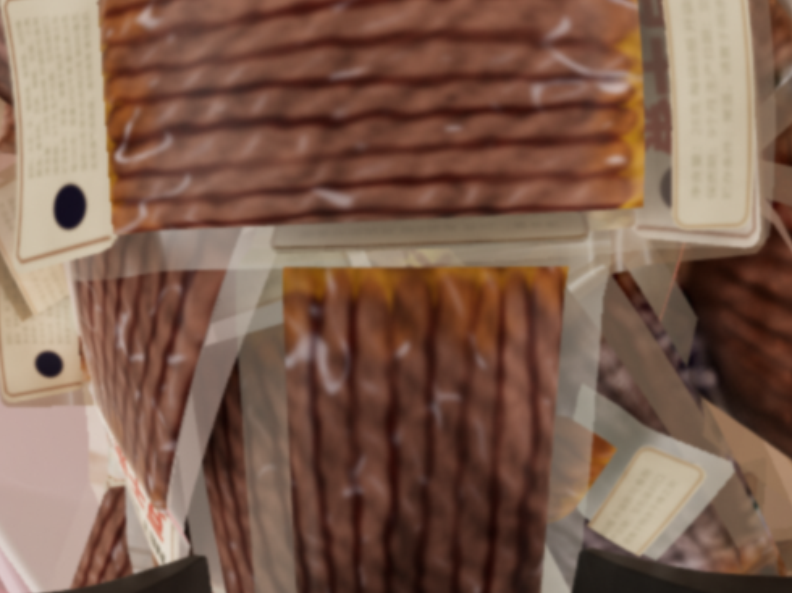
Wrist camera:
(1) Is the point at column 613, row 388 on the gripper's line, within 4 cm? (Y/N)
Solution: N
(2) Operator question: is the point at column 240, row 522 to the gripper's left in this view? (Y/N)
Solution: Y
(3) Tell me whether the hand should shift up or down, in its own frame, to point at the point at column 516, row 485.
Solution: up
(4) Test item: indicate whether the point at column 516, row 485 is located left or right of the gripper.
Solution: right
